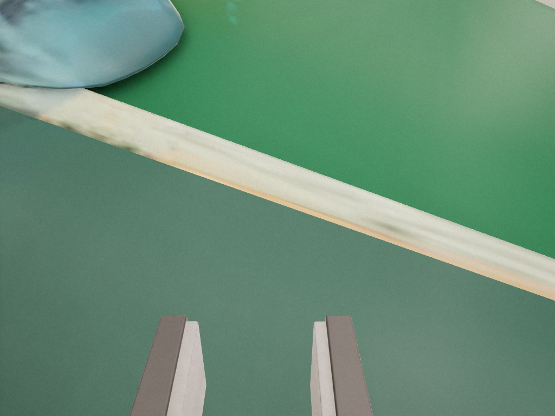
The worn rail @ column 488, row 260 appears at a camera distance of 37 cm.
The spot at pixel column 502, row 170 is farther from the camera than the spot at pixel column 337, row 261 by 11 cm.
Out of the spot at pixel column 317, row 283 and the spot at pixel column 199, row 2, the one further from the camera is the spot at pixel column 199, row 2.
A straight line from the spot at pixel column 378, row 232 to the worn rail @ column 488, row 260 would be 9 cm long.
